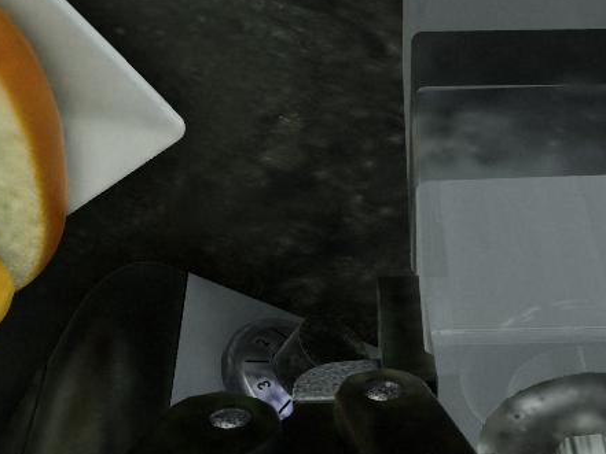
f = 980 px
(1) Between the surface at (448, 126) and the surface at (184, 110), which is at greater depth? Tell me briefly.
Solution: The surface at (184, 110) lies farther out.
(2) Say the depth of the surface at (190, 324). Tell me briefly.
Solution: Its depth is about 29.9 centimetres.
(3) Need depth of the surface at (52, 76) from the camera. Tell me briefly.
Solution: I'd say 27.3 centimetres.
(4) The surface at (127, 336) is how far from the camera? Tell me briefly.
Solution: That's 28.6 centimetres.
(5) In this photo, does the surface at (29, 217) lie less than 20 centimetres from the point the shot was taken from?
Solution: No.
